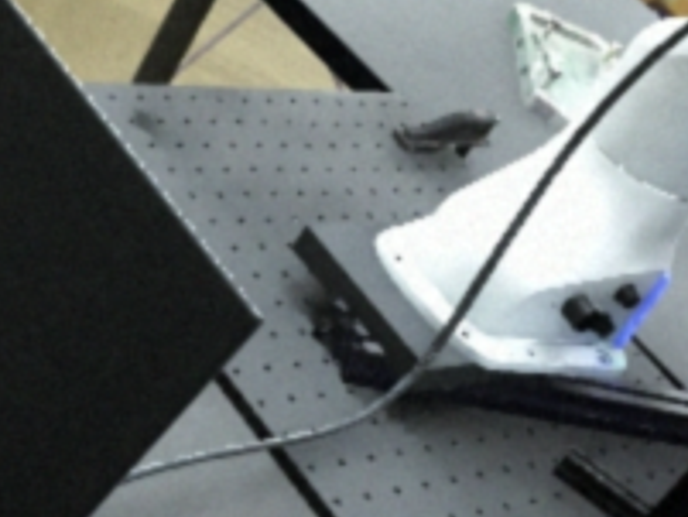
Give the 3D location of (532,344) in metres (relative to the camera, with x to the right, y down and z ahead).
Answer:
(0.135, 0.063, 1.328)

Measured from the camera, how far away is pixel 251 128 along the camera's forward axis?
1501mm

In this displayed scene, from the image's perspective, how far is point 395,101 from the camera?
1.688 meters

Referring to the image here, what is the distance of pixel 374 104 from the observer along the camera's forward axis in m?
1.660

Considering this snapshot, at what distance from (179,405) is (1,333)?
125mm

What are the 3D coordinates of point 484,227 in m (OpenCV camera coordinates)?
(0.098, -0.021, 1.302)

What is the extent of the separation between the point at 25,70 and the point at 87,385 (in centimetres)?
17.7

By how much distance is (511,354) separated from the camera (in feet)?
4.274

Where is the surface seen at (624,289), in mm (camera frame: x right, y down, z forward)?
(201, 23, 1333)

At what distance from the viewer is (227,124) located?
148.4 cm

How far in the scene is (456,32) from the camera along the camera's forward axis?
76.49 inches

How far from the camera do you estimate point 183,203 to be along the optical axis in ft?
4.430

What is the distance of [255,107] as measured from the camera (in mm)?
1534

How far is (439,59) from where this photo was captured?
1.861 m

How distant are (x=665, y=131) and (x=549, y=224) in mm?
100

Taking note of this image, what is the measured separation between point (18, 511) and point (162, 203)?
17.5cm
